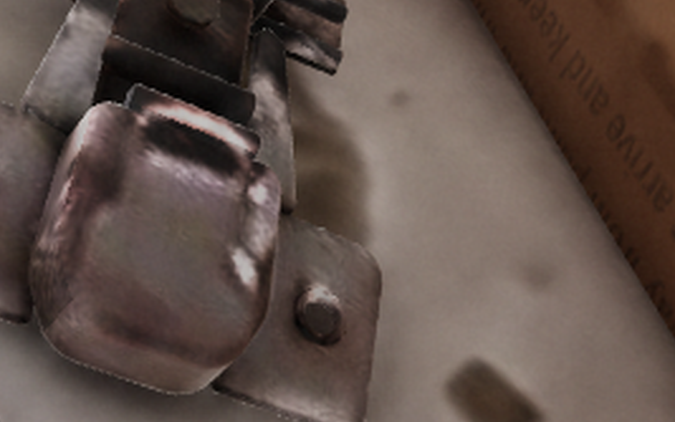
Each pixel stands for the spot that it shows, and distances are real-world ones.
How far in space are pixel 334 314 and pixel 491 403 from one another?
2.7 centimetres

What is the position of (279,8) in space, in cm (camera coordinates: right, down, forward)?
(-0.8, -2.7, 25.6)

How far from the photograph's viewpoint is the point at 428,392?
234mm

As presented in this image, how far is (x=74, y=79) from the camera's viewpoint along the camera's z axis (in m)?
0.220

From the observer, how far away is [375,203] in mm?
261

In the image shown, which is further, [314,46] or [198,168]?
[314,46]

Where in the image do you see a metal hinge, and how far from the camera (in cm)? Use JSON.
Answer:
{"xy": [137, 271], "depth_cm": 20.2}

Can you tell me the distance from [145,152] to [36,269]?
1.8 centimetres

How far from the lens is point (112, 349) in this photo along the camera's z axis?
201 millimetres

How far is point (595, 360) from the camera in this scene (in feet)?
0.851

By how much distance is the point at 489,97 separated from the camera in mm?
302

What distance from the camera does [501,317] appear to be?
0.256 m

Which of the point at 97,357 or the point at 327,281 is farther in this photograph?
the point at 327,281

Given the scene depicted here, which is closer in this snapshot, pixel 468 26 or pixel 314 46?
pixel 314 46

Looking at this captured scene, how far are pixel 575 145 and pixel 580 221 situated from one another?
0.016 meters

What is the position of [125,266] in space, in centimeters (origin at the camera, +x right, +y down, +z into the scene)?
(-2.3, 0.6, 20.1)

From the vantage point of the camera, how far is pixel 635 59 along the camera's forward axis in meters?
0.288
